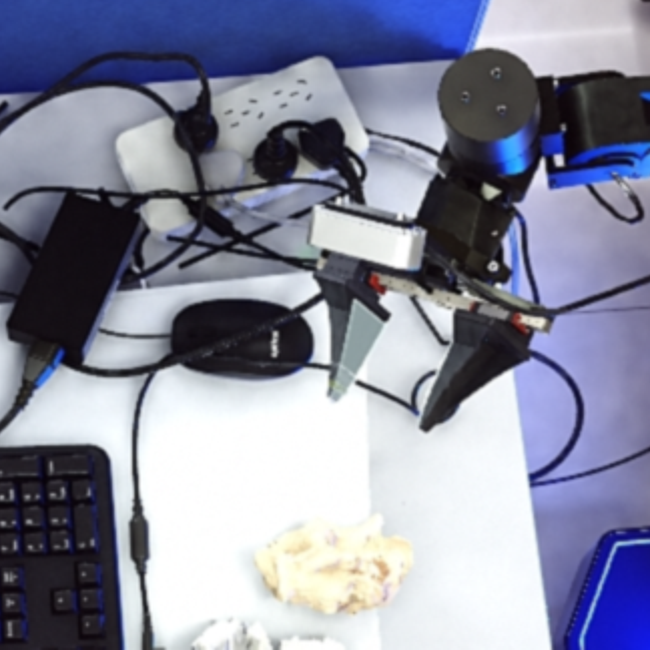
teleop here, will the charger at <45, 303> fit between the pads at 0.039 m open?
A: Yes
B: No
B
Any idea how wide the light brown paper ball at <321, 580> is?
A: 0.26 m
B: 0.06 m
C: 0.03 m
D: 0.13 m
B
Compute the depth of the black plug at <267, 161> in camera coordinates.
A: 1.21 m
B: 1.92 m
B
